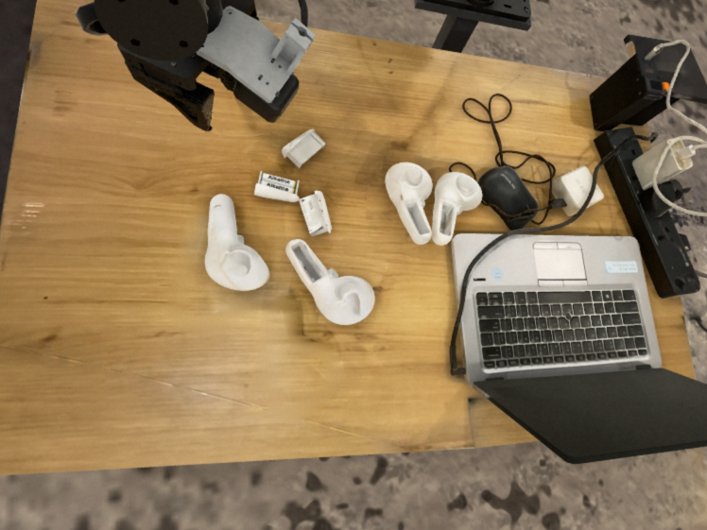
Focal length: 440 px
* **the black power strip located at (663, 235) z-depth:** 26 inches
* **the black computer mouse located at (508, 182) behind the point at (243, 31) (depth):** 11 inches
* **further back: the laptop located at (534, 294) or the white controller located at (344, 297):** the laptop
* **the point at (656, 284) observed depth:** 26 inches
* **depth excess of the point at (581, 4) over the white battery pack located at (282, 189):** 21 inches
* **the point at (255, 481)/the point at (594, 52) farther from lens:** the point at (594, 52)
* **distance from camera to the point at (527, 450):** 30 inches
* **camera depth of the point at (426, 496):** 28 inches
